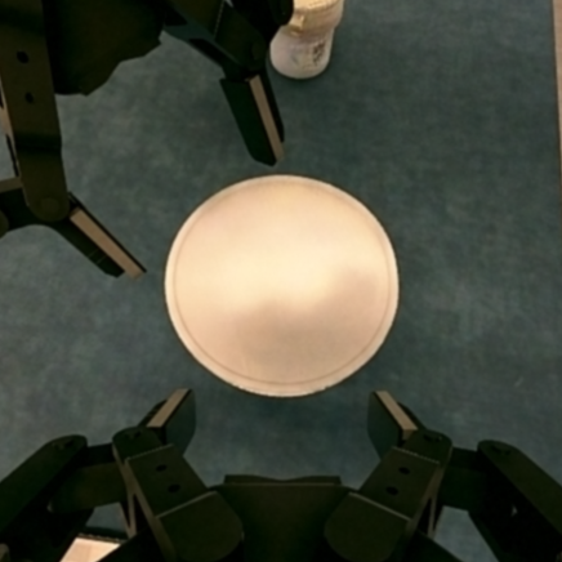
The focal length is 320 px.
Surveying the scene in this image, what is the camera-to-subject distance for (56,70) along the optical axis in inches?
4.15

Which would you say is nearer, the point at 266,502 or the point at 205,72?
the point at 266,502

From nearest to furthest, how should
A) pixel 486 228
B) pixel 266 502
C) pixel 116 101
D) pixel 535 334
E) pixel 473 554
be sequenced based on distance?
pixel 266 502
pixel 473 554
pixel 535 334
pixel 486 228
pixel 116 101

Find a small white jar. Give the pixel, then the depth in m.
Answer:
(312, 53), 0.270 m

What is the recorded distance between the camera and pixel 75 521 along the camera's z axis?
0.082 meters

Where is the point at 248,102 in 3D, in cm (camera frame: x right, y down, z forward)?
(-1.4, -7.3, 15.2)

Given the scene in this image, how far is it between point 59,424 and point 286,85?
29.4 centimetres

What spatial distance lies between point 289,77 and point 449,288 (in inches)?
8.22

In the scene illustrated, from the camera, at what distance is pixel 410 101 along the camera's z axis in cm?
27.9

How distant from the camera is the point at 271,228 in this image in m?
0.150

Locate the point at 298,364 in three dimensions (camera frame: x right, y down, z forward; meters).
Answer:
(0.007, 0.035, 0.125)

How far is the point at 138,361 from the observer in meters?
0.197

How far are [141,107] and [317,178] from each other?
0.151 m

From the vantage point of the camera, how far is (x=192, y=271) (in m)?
0.141

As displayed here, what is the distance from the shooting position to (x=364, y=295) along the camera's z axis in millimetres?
136

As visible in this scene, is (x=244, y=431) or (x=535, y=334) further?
(x=535, y=334)

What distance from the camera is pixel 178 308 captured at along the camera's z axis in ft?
0.440

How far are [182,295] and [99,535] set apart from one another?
14.9cm
